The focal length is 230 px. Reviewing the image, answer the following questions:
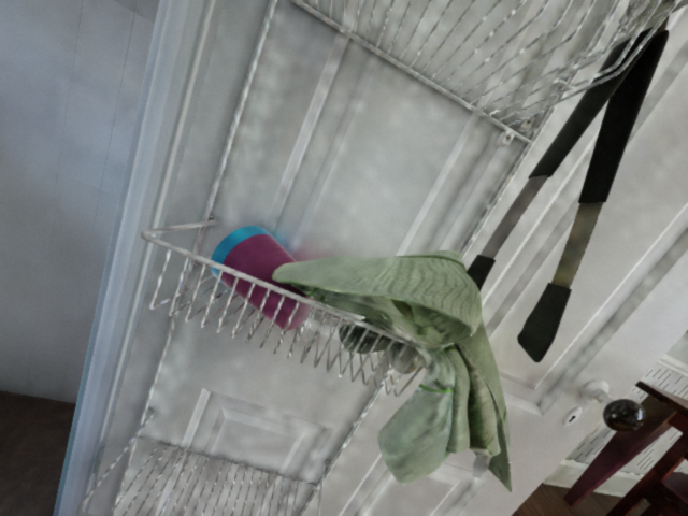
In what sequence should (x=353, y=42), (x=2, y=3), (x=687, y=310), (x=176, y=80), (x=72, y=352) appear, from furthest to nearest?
(x=72, y=352)
(x=2, y=3)
(x=687, y=310)
(x=176, y=80)
(x=353, y=42)

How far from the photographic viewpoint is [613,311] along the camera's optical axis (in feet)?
1.172

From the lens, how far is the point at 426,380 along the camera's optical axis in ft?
0.601

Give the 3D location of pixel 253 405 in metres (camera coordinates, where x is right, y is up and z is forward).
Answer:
(-0.149, -0.242, 0.378)

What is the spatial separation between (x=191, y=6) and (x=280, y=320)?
36.1cm

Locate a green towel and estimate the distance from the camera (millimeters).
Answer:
(477,421), 187 millimeters

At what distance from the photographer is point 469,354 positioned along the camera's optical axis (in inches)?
8.10

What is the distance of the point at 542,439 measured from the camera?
16.30 inches

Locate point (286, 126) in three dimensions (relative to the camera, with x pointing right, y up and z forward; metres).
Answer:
(-0.065, 0.150, 0.262)

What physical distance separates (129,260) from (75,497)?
0.539 metres

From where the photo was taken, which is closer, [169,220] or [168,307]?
[169,220]

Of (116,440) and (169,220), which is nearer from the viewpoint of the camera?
(169,220)

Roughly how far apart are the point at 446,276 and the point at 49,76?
2.798 feet

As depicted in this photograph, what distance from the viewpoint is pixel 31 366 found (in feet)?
2.174

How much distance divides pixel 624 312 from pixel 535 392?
184 mm

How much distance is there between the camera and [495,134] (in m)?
0.278

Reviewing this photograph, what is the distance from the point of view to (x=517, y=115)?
0.882ft

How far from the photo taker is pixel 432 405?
0.555ft
